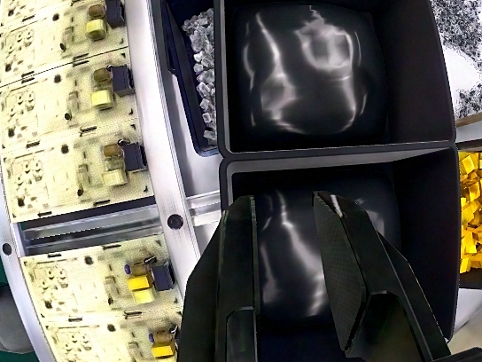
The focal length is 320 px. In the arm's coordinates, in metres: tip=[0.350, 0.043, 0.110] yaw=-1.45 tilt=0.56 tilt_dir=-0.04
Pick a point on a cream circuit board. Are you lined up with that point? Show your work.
Cream circuit board: at (52, 103)
Going straight down, the gripper lands at: (258, 191)
Gap right in the picture: about -0.174 m
Gap up in the picture: about 0.071 m
Picture right, in the arm's axes = (cos(yaw), sin(yaw)) = (cos(-1.45), sin(-1.45)) = (0.121, -0.993)
Picture up, in the arm's axes = (-sin(yaw), cos(yaw)) = (0.993, 0.121)
Move = gap right * picture right + gap up * picture up = -0.174 * (0.121, -0.993) + 0.071 * (0.993, 0.121) = (0.049, 0.181) m
Target = tip + move = (0.350, 0.043) + (0.049, 0.181) = (0.399, 0.224) m
Distance to move = sqrt(0.049^2 + 0.181^2) = 0.188 m
Lined up (within 0.02 m)? 0.188 >= 0.02, so no
